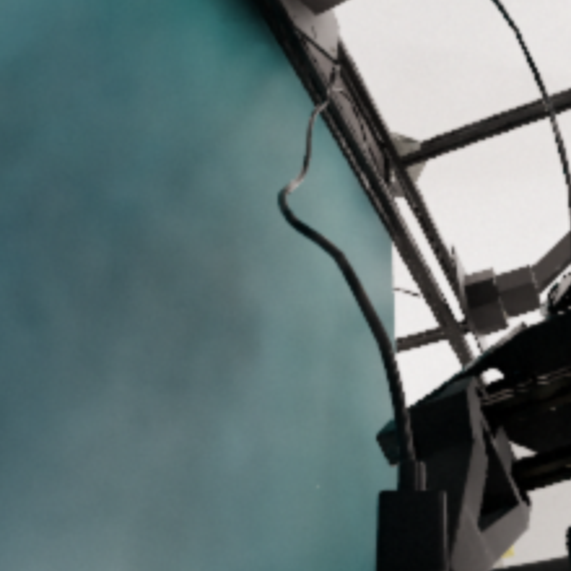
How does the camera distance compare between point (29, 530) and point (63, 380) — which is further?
point (63, 380)

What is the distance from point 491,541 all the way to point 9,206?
183 millimetres

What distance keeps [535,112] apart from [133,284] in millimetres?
576

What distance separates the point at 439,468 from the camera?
161 mm

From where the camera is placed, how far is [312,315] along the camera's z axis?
354 mm

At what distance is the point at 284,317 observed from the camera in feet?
1.044

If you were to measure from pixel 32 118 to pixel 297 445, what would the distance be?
0.205 m

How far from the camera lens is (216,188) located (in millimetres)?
291

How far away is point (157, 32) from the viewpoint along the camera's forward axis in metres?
0.274

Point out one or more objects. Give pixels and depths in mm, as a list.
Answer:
- usb plug (411,533): 98 mm

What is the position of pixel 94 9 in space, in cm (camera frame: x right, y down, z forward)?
(-9.4, -12.8, 22.9)

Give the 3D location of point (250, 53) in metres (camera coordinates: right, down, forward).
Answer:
(-0.029, -0.172, 0.384)

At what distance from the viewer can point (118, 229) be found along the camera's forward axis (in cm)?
21.3

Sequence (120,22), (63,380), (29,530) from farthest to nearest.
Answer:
1. (120,22)
2. (63,380)
3. (29,530)

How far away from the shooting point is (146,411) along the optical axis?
0.653ft

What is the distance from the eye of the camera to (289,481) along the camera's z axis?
0.269 m

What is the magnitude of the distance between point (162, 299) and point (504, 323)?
676mm
